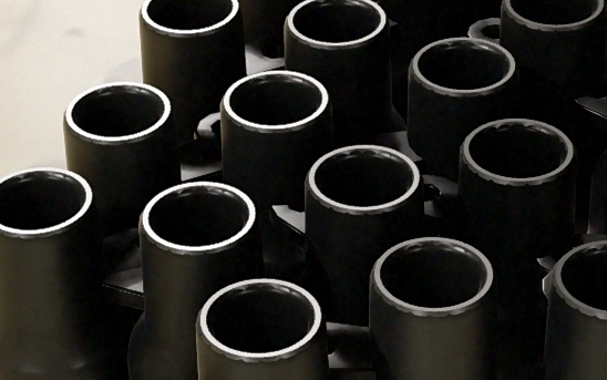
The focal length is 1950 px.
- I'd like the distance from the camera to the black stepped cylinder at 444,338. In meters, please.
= 0.279
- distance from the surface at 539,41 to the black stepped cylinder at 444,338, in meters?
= 0.079
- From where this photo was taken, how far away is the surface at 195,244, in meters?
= 0.309
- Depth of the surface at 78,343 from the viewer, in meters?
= 0.307
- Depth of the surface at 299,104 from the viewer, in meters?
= 0.329
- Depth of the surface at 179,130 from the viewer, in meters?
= 0.351
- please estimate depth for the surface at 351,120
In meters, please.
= 0.343
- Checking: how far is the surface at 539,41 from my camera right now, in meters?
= 0.339
